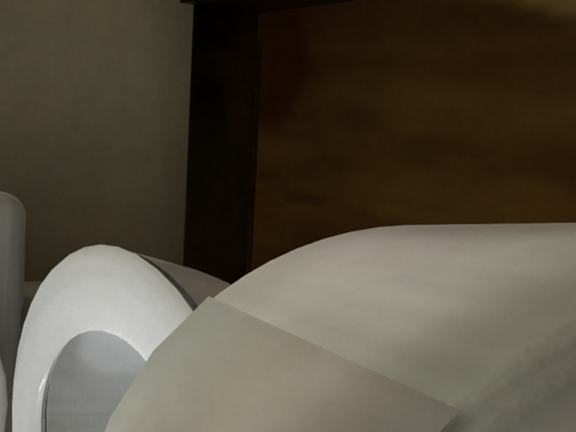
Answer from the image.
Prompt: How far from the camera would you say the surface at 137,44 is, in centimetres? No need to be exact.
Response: 132

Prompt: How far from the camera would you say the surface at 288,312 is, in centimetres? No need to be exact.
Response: 11

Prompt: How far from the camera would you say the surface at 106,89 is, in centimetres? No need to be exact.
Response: 130

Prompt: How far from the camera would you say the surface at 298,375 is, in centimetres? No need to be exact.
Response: 9

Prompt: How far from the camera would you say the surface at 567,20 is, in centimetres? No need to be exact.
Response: 95

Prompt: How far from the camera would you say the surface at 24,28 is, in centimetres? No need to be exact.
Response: 124

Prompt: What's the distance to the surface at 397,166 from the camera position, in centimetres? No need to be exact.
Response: 116

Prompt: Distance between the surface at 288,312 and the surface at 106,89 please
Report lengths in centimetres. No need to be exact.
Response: 122

